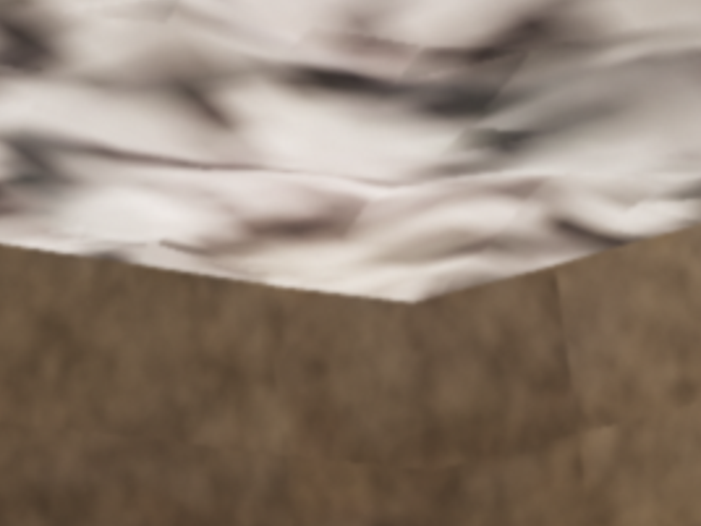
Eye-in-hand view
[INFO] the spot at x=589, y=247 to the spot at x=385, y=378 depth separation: 3.7 centimetres.
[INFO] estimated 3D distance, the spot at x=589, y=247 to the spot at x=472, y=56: 5.2 centimetres.
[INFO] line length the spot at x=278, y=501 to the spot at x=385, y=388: 1.1 centimetres.
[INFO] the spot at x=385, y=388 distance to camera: 13.6 centimetres.
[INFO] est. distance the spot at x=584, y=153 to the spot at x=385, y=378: 2.2 centimetres.
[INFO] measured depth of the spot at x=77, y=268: 13.2 centimetres.
